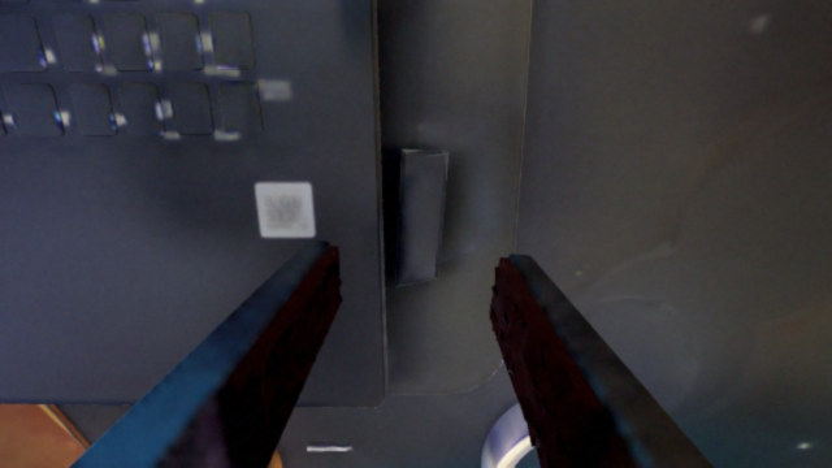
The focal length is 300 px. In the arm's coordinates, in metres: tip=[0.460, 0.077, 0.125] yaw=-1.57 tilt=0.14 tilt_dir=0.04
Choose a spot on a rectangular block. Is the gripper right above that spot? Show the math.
Rectangular block: at (427, 183)
Going straight down, the gripper lands at: (418, 242)
Offset right in the image ≈ 0.002 m
Offset up in the image ≈ 0.021 m
Image right, in the arm's axes = (cos(yaw), sin(yaw)) = (cos(-1.57), sin(-1.57)) = (0.001, -1.000)
Image up, in the arm's axes = (-sin(yaw), cos(yaw)) = (1.000, 0.001)
Move = offset right × image right + offset up × image up = 0.002 × (0.001, -1.000) + 0.021 × (1.000, 0.001) = (0.021, -0.002) m
New position = tip + move = (0.460, 0.077) + (0.021, -0.002) = (0.481, 0.075) m
Length of the move = √(0.021² + (-0.002)²) = 0.021 m
Lined up (within 0.02 m)? 0.021 ≥ 0.02, so no
